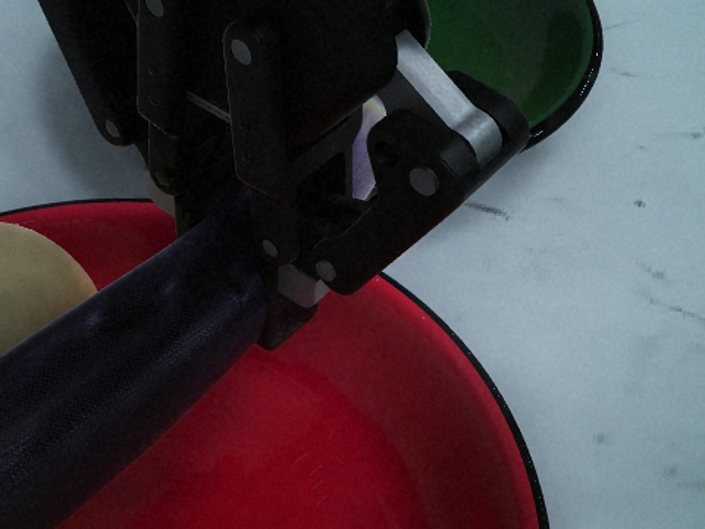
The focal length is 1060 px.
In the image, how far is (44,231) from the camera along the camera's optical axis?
0.354m

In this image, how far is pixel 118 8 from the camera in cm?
27.8

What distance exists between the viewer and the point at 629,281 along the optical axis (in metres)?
0.401

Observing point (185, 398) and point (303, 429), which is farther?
point (303, 429)

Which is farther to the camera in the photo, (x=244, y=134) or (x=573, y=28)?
(x=573, y=28)

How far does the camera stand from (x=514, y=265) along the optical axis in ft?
1.322

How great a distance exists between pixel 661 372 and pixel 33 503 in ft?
0.732

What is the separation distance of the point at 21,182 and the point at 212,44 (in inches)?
8.18

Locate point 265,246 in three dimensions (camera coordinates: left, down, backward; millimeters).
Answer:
(21, -4, -259)

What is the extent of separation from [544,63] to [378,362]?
0.630 feet

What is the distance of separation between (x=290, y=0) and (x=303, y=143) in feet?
0.122

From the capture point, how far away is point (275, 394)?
13.77 inches

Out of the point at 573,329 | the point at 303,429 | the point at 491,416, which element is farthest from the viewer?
the point at 573,329

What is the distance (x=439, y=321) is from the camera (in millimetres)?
334

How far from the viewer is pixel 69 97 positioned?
17.77 inches

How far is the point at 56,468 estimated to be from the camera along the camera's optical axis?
245 millimetres

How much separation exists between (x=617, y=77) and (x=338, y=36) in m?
0.310

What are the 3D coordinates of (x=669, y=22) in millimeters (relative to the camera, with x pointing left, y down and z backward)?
(-154, -117, -521)

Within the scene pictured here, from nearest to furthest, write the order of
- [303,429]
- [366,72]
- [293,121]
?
[366,72] < [293,121] < [303,429]

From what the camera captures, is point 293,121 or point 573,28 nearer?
point 293,121

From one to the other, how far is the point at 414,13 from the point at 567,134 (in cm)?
25.8

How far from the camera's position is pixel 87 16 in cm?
26.2

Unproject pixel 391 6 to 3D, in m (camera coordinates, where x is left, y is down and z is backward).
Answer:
(-0.008, -0.051, -0.212)
